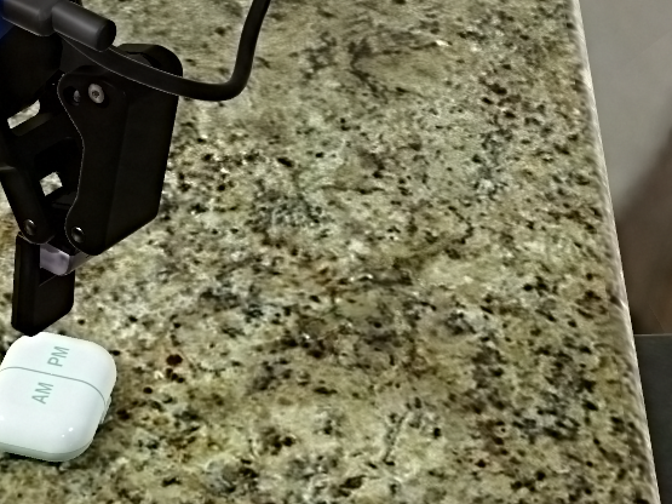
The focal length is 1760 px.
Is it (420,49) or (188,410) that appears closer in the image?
(188,410)

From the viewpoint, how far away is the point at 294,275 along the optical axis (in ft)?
2.579

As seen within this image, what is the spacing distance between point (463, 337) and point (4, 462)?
8.28 inches

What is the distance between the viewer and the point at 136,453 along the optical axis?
68.4 cm

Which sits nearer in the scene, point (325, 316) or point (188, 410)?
point (188, 410)

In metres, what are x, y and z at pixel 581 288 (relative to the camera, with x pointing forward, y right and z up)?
(0.808, 0.113, -0.017)

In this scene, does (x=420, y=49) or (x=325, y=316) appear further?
(x=420, y=49)

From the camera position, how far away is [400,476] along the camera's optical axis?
0.694 meters

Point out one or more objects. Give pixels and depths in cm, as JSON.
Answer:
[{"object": "white case", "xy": [26, 406], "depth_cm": 66.4}]

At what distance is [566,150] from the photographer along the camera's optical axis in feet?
2.951

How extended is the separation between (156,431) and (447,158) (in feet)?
0.827

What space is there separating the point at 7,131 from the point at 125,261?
11.19 inches

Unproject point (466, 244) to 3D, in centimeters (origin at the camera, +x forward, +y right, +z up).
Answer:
(82.3, 6.1, 0.4)

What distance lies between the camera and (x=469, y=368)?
0.752m

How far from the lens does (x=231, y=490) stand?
67.6cm

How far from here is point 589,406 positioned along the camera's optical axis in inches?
29.28

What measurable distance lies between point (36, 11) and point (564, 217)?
51.7 cm

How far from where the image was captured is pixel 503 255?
820mm
